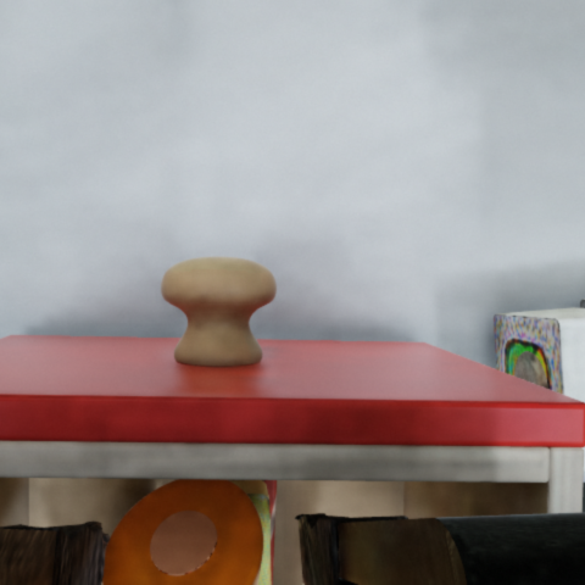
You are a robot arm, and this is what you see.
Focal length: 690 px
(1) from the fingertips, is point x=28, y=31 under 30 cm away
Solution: Yes
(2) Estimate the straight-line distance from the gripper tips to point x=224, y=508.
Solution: Approximately 0.9 cm
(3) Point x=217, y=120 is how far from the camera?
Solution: Approximately 19.0 cm
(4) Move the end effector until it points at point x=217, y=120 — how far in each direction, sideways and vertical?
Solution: 0.2 cm to the right and 9.8 cm up
